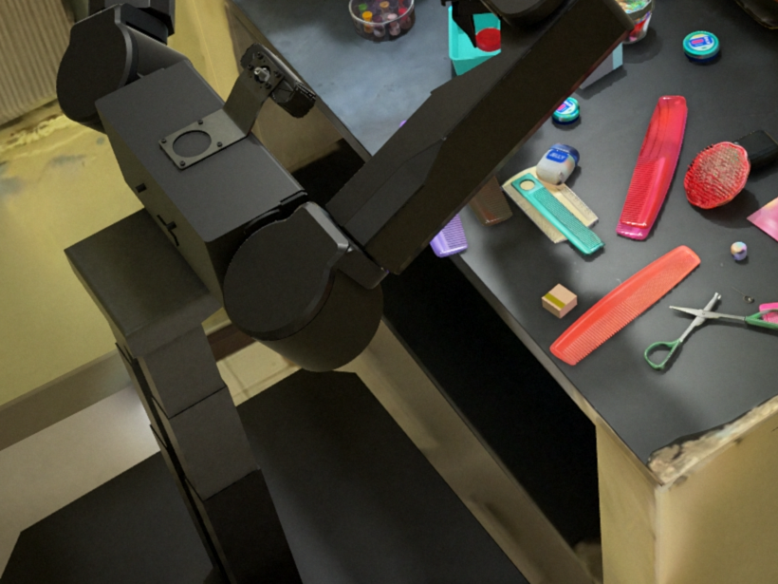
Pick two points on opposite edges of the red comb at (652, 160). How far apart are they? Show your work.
Physical size: about 4.4 cm
Endpoints: (638, 156), (673, 167)
Size in the image = sqrt((673 - 638)^2 + (167 - 156)^2) = 37 px
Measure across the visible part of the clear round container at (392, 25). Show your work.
Physical size: about 7.7 cm
Endpoints: (355, 32), (414, 22)
Size in the image = sqrt((414 - 355)^2 + (32 - 22)^2) = 60 px
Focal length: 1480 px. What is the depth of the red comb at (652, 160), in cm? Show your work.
Distance from the camera = focal length * physical size / size in the image = 1480 * 4.4 / 37 = 176.0 cm
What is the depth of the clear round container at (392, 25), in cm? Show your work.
Distance from the camera = focal length * physical size / size in the image = 1480 * 7.7 / 60 = 189.9 cm
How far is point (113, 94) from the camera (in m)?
1.565
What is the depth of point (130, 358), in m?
1.676
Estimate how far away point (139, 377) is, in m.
1.701
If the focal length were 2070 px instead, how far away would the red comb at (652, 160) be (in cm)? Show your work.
Distance from the camera = focal length * physical size / size in the image = 2070 * 4.4 / 37 = 246.2 cm
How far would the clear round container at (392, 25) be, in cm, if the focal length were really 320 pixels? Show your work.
Distance from the camera = focal length * physical size / size in the image = 320 * 7.7 / 60 = 41.1 cm
